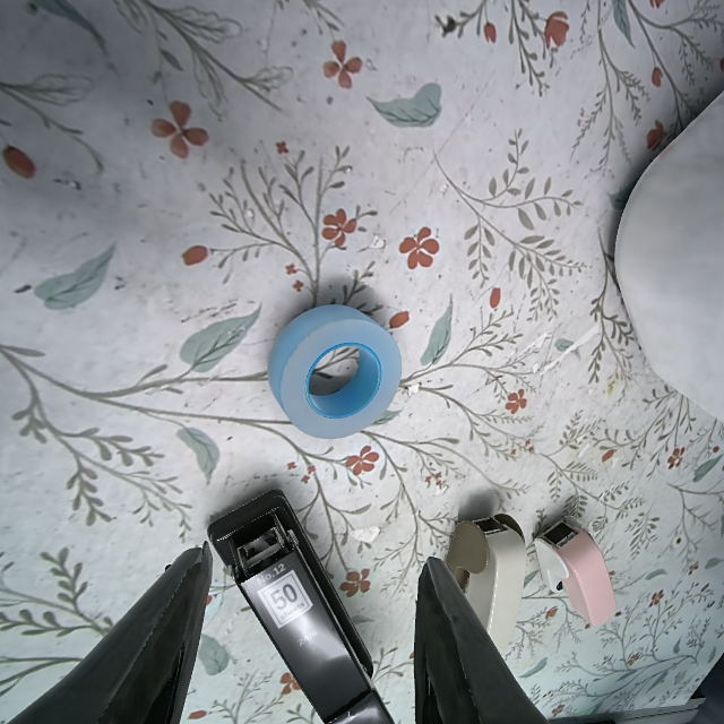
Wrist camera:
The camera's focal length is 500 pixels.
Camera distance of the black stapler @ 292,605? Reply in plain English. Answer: It's about 185 mm away.
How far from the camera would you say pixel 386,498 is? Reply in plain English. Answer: The camera is 240 mm from pixel 386,498.
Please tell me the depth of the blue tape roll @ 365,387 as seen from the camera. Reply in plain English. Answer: The blue tape roll @ 365,387 sits about 194 mm away.
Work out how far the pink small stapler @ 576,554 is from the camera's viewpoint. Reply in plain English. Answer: The pink small stapler @ 576,554 sits about 286 mm away.
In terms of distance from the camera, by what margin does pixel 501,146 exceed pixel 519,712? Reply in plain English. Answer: I'd say 133 mm.
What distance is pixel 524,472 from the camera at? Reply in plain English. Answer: I'd say 281 mm.
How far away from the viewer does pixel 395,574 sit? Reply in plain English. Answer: 265 mm or so.
